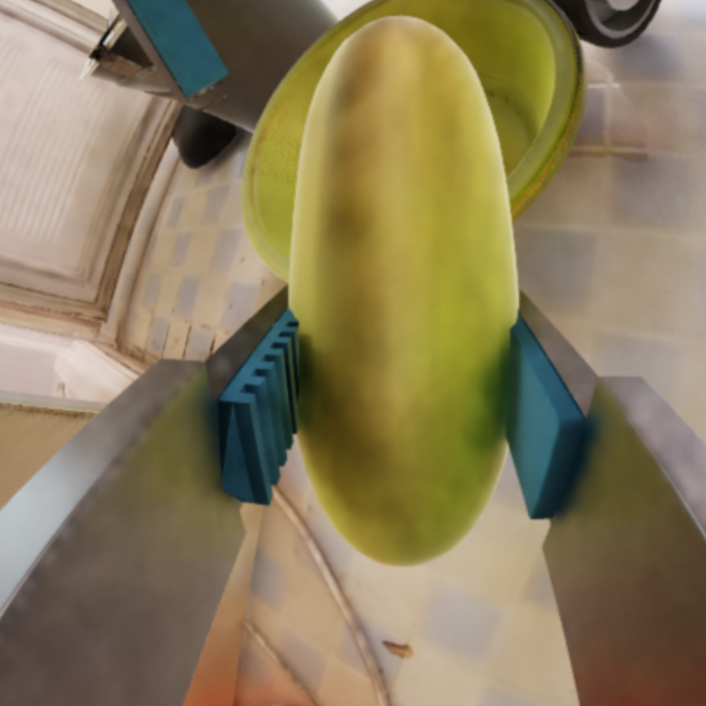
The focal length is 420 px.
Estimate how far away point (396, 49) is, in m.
0.069
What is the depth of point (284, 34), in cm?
41.1
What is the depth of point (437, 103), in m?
0.065
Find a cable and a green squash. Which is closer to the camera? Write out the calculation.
Cable: at (372, 665), depth ~ 31.1 cm
Green squash: at (397, 105), depth ~ 6.4 cm
Comparison: 6.4 < 31.1
Answer: green squash
